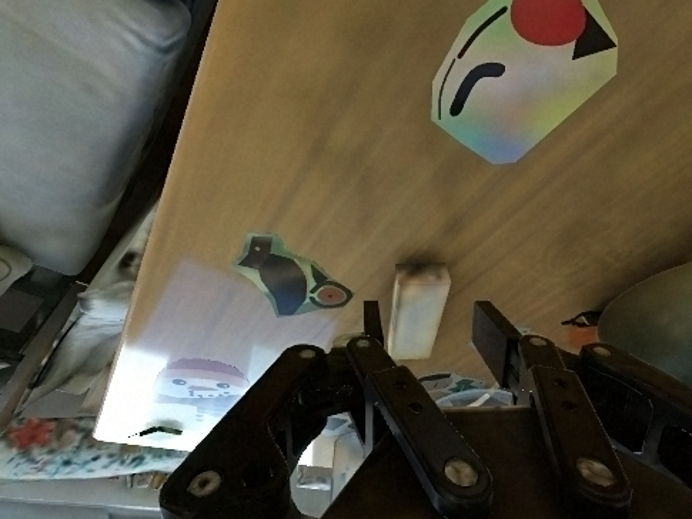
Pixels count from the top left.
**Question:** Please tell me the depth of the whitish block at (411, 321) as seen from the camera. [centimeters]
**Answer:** 19.0

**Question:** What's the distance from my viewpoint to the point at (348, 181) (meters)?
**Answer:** 0.143

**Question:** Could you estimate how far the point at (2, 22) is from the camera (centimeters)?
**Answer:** 53.7

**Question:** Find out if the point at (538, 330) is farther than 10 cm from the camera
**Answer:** Yes

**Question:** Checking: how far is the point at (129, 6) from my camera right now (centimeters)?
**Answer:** 52.5

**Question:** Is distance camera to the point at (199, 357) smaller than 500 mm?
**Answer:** Yes

